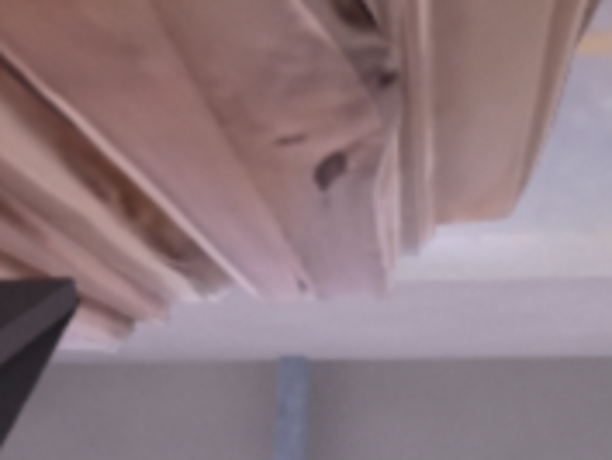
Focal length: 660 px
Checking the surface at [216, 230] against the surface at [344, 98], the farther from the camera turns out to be the surface at [216, 230].
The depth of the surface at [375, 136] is 336 mm.
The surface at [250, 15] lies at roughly 246 mm from the camera.
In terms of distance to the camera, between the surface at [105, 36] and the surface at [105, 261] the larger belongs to the surface at [105, 261].
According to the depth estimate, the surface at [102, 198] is 460 mm from the camera.
